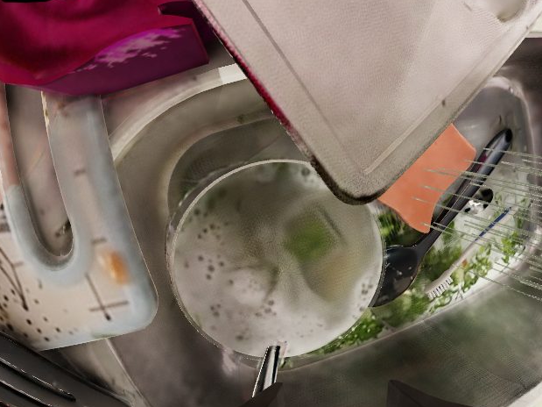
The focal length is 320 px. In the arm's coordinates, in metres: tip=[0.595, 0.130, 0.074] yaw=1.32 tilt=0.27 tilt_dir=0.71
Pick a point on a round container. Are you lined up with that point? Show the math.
Round container: pixel (277, 255)
Spot straight below the gripper: (283, 257)
Error right in the picture ≈ -0.006 m
Error up in the picture ≈ 0.002 m
Picture right, in the arm's axes = (cos(yaw), sin(yaw)) = (cos(1.32), sin(1.32)) = (0.248, 0.969)
Picture up, in the arm's axes = (-sin(yaw), cos(yaw)) = (-0.969, 0.248)
Move = error right * picture right + error up * picture up = -0.006 * (0.248, 0.969) + 0.002 * (-0.969, 0.248) = (-0.003, -0.005) m
Target = tip + move = (0.595, 0.130) + (-0.003, -0.005) = (0.592, 0.125) m
Distance to move = sqrt((-0.003)^2 + (-0.005)^2) = 0.006 m
Lined up (within 0.02 m)? 0.006 < 0.02, so yes
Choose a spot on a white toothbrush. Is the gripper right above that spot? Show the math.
White toothbrush: pixel (432, 289)
Spot straight below the gripper: (283, 257)
Error right in the picture ≈ 0.170 m
Error up in the picture ≈ -0.077 m
Picture right, in the arm's axes = (cos(yaw), sin(yaw)) = (cos(1.32), sin(1.32)) = (0.248, 0.969)
Picture up, in the arm's axes = (-sin(yaw), cos(yaw)) = (-0.969, 0.248)
Move = error right * picture right + error up * picture up = 0.170 * (0.248, 0.969) + (-0.077) * (-0.969, 0.248) = (0.117, 0.146) m
Target = tip + move = (0.595, 0.130) + (0.117, 0.146) = (0.712, 0.276) m
Distance to move = sqrt(0.117^2 + 0.146^2) = 0.187 m
Lined up (within 0.02 m)? 0.187 >= 0.02, so no
